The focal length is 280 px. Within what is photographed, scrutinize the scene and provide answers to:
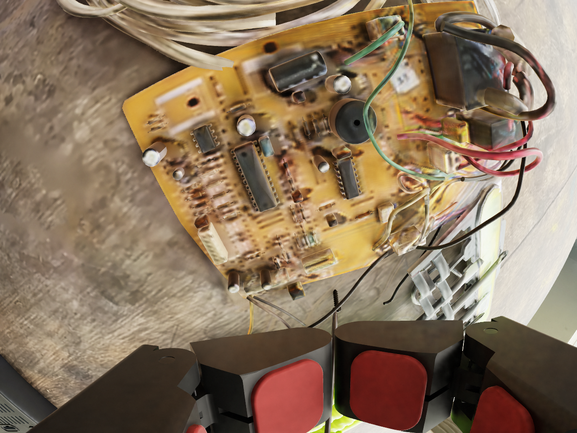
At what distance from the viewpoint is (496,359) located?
62mm

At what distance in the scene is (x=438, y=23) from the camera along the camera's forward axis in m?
0.07

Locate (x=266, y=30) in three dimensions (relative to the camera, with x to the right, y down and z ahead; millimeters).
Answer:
(-8, -67, 86)

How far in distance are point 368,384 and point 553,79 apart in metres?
0.32

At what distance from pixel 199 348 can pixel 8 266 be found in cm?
10.8

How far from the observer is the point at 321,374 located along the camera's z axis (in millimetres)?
93

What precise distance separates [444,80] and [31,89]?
0.547 feet

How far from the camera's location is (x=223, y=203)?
0.11 meters

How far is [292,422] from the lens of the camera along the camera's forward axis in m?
0.08

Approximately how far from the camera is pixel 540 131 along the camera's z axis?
0.18 metres

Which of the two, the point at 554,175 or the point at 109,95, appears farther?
the point at 554,175

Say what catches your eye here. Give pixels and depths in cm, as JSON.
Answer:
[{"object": "orange circuit board", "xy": [360, 159], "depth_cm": 11.4}]

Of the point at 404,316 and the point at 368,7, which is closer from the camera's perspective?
the point at 368,7

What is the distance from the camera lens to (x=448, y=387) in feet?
0.27

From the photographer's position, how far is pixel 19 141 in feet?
0.25

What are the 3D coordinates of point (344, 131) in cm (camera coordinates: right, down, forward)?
(2.0, -3.1, 9.9)

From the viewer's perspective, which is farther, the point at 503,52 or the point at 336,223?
the point at 336,223

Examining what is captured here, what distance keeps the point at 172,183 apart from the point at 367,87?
0.09 meters
